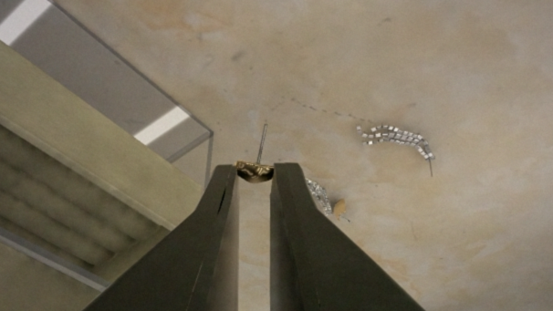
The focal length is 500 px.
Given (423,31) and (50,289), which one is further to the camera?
(423,31)

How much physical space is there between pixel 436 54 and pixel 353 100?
41 millimetres

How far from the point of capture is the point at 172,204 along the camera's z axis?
19.5 centimetres

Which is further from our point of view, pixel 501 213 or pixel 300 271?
pixel 501 213

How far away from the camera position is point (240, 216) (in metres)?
0.293

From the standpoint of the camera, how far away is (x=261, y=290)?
35.2cm

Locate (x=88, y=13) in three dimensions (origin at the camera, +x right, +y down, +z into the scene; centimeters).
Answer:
(-7.6, -5.7, 20.1)

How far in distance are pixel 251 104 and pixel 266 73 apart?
1.9 centimetres

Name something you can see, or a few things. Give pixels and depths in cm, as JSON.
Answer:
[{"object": "silver dangling earring", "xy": [409, 139], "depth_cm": 24.9}]

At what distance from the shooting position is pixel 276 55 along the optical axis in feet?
0.712

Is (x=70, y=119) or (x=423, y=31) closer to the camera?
(x=70, y=119)

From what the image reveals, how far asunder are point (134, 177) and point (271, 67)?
0.256 feet

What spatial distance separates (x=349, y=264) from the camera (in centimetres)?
8.3

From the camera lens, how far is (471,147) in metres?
0.259

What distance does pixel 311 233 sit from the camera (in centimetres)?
9.3

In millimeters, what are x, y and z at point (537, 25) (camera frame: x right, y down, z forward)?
(107, -54, 211)

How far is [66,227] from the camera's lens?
21.1 centimetres

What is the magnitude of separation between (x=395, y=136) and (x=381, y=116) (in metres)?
0.013
